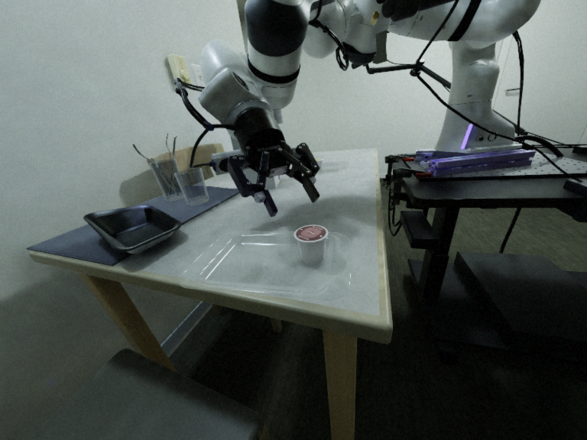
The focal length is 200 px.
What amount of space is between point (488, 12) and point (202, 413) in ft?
3.581

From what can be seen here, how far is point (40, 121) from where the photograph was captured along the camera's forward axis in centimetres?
58.4

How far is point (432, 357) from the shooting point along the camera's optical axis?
2.790ft

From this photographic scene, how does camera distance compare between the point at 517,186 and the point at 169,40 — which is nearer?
the point at 517,186

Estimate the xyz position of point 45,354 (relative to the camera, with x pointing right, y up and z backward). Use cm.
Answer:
(-75.3, -40.7, -61.8)

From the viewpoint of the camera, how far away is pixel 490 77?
22.69 inches

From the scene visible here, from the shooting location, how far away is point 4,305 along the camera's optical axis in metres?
0.544

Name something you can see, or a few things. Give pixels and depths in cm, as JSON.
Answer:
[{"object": "black tray", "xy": [136, 228], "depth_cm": 50.2}, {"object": "clear plastic tray", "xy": [252, 260], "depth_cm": 33.0}, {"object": "drinking glass", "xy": [196, 183], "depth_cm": 59.8}, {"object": "white coffee pod", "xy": [313, 245], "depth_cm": 28.6}]

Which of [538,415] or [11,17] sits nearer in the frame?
[11,17]

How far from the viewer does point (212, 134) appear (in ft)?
3.939

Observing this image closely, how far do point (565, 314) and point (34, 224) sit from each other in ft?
5.777

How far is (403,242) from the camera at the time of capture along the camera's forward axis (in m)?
1.593

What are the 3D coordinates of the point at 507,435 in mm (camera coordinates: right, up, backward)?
(664, -669, -631)

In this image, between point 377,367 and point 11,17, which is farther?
point 377,367

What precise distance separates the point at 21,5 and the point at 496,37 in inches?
49.14

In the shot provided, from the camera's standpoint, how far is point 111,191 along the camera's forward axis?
0.751 meters

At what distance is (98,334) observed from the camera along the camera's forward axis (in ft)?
2.420

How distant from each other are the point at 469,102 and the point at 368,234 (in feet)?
1.971
